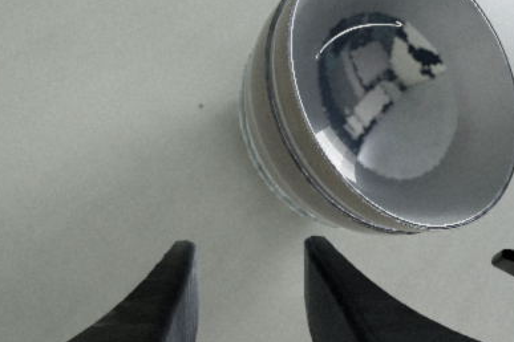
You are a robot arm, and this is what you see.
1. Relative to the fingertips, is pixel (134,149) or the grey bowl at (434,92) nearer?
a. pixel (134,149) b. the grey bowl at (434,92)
a
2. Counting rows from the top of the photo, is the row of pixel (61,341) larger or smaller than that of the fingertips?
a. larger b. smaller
a
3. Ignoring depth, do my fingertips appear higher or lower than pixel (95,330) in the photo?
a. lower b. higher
b
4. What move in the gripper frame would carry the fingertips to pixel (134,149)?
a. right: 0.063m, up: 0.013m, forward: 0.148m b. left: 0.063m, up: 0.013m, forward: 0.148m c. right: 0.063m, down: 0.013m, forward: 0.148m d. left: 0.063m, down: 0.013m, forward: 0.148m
d
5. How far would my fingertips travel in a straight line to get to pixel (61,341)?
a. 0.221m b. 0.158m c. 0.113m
b
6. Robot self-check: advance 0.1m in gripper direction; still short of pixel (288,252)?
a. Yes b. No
a
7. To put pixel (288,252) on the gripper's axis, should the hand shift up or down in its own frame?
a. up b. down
b
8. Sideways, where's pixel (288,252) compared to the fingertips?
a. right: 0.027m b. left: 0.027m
a
